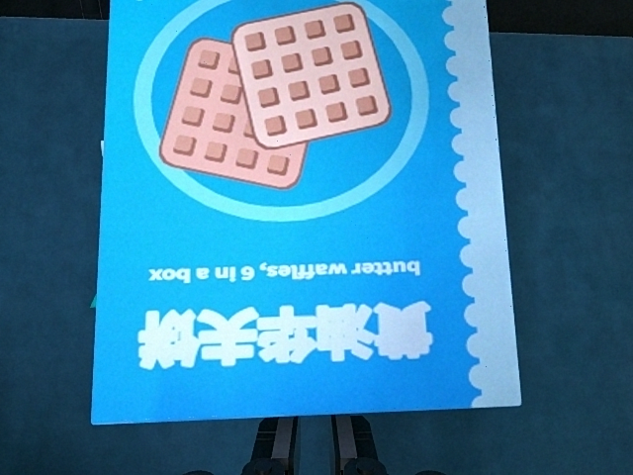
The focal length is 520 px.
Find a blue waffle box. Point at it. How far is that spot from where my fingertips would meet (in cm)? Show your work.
Where the fingertips would meet: pixel (314, 435), depth ≈ 18.6 cm
Blue waffle box: pixel (333, 236), depth ≈ 17.4 cm
Ahead = object depth - fingertip depth = 17.4 - 18.6 = -1.2 cm
Right of the fingertips ≈ 0.6 cm
Down from the fingertips ≈ -7.1 cm
Straight-line distance = √(ahead² + right² + down²) = √((-1.2)² + 0.6² + (-7.1)²) = 7.2 cm
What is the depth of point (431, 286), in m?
0.170
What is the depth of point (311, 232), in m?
0.174
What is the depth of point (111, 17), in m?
0.189
